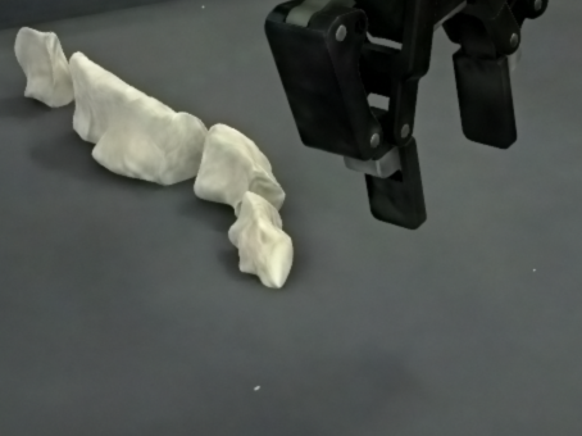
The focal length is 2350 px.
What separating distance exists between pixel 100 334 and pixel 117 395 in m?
0.050

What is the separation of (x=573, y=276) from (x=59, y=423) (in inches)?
8.67

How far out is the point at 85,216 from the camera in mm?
1040

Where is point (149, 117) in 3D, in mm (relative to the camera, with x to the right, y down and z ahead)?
(-64, -45, 1061)

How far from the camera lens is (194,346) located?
3.041 feet

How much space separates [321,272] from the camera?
0.975 meters

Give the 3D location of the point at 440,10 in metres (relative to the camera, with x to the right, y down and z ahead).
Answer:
(0.053, -0.073, 0.828)

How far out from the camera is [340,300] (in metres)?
0.952

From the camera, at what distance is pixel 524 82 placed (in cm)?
113.6

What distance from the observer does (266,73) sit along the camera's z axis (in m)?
1.170

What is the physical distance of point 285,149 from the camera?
108.7cm

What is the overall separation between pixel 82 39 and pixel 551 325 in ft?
1.307

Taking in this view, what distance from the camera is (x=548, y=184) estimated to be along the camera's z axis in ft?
3.390

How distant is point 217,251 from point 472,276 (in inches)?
4.43

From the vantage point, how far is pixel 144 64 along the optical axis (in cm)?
119.2

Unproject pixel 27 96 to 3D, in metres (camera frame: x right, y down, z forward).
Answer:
(-0.129, -0.059, 1.159)
